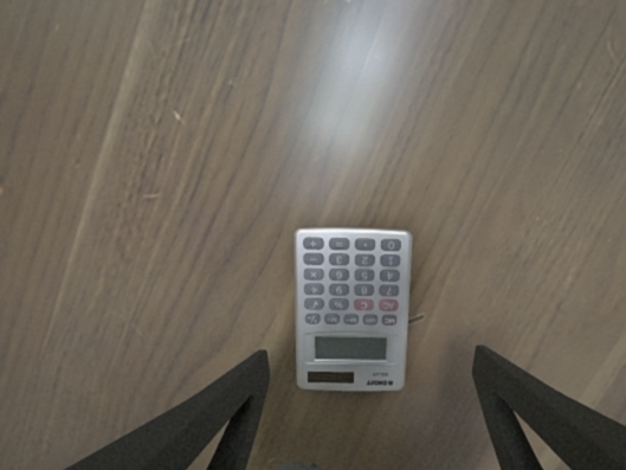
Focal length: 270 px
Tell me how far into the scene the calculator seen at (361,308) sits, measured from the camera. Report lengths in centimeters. 13.3 centimeters
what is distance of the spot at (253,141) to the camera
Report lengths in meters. 0.138 meters
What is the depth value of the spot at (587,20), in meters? 0.097 meters
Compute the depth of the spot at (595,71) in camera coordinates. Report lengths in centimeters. 10.0 centimeters
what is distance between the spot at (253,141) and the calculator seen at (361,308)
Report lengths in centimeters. 9.6 centimeters
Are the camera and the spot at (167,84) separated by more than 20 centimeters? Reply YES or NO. NO
